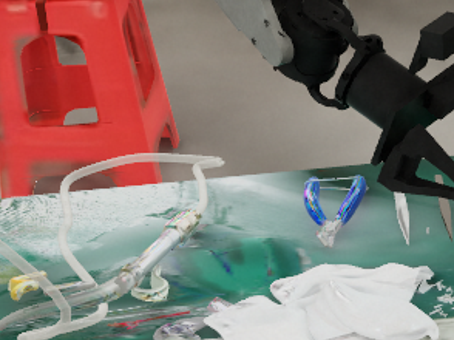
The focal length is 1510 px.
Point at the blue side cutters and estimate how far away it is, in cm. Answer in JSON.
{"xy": [323, 221], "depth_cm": 143.4}
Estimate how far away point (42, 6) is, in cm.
291.8
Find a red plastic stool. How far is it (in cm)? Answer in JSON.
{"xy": [36, 142], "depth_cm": 306.0}
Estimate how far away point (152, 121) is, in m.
3.132
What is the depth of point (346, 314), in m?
1.297
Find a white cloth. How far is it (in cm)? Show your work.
Location: (354, 300)
Endpoints: (203, 318), (410, 299)
Apparent size = √((410 − 203)² + (318 − 299)²) = 208 px
Physical size ≈ 18.2 cm
Depth = focal length × physical size ÷ apparent size = 1510 × 18.2 ÷ 208 = 132.1 cm
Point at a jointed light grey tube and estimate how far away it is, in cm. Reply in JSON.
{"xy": [98, 294], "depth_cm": 133.7}
